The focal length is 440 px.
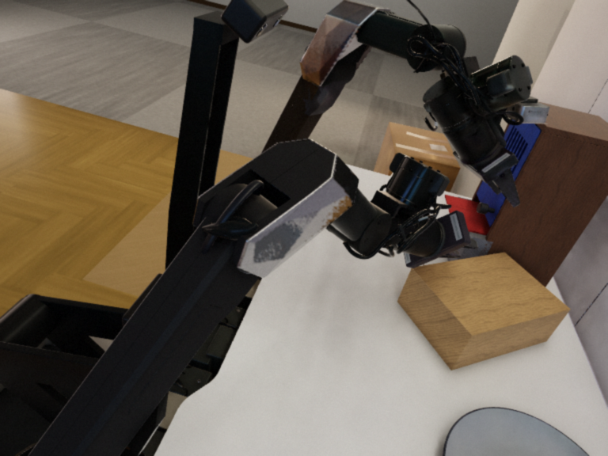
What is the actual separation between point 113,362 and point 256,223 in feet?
0.569

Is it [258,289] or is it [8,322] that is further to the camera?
[8,322]

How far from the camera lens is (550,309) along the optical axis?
2.327 ft

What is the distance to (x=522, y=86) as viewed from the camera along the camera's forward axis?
537 millimetres

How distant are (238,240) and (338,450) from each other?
329 mm

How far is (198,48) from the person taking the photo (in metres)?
0.465

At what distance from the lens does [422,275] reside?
2.360ft

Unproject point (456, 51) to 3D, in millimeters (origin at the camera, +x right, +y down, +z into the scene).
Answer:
(183, -212, 533)

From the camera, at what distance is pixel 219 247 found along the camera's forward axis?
0.366 metres

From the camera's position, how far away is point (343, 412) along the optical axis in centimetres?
57.9

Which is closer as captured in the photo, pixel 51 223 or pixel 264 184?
pixel 264 184

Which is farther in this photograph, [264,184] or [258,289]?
[258,289]

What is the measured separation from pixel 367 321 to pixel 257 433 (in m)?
0.267

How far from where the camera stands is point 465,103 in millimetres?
586

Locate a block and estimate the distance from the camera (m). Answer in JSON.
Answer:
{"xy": [472, 291], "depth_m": 0.709}

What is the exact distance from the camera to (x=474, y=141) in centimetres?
60.7

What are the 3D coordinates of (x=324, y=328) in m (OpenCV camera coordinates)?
(0.033, 0.157, 0.693)

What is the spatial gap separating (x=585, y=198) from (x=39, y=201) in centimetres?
211.1
